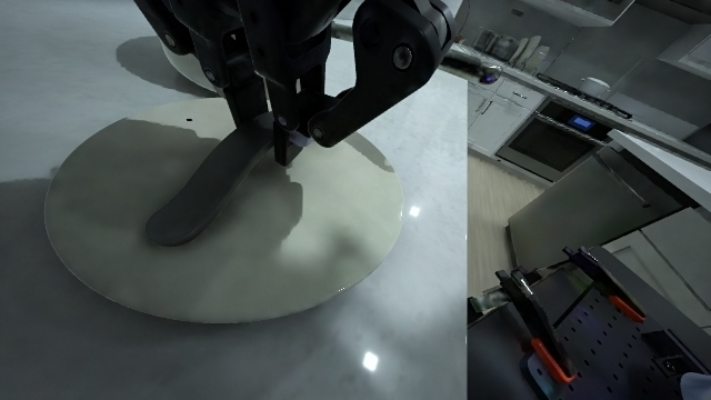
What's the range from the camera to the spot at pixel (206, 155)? approx. 13.3cm
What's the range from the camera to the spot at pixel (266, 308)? approx. 8.6cm
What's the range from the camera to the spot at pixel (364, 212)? approx. 13.8cm
